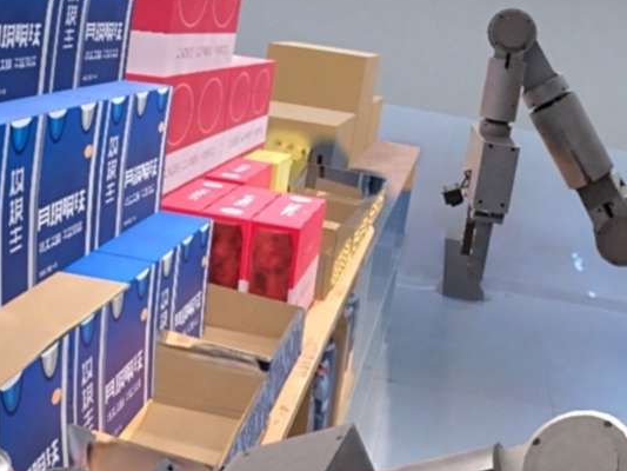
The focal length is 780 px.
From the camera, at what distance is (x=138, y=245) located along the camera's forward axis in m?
0.885

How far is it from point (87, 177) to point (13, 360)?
0.274 metres

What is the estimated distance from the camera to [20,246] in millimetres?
686

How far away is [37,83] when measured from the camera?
2.579 feet

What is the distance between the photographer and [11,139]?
63.8cm

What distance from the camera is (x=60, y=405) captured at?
645mm

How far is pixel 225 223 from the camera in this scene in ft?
3.407

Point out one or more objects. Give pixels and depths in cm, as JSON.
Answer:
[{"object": "blue box", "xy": [126, 203], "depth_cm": 91.7}]

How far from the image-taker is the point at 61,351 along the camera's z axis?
63.7 centimetres

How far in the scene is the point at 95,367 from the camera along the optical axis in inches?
28.08

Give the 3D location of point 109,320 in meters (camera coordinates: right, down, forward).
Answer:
(-0.196, 0.077, 0.734)

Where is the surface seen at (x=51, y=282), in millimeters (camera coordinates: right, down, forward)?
(-257, 40, 739)
